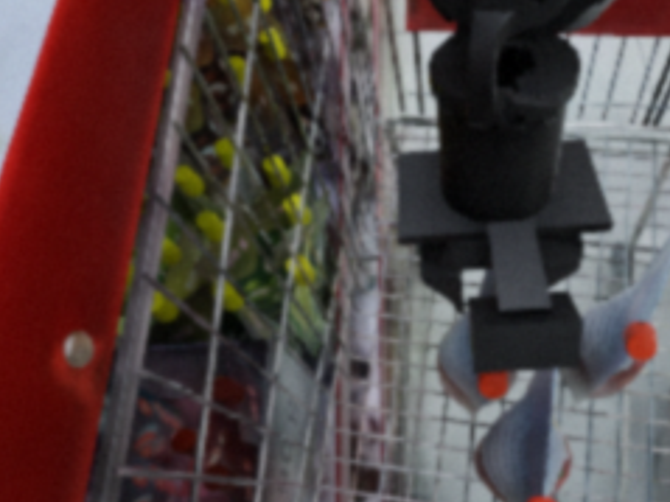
camera range to the spot at (388, 77): 52.0 in
distance the spot at (301, 107) to the spot at (545, 189): 14.6 in
the spot at (545, 189) depth: 9.2 in
nearer item, the spot at (301, 107) vs the spot at (564, 12): the spot at (564, 12)
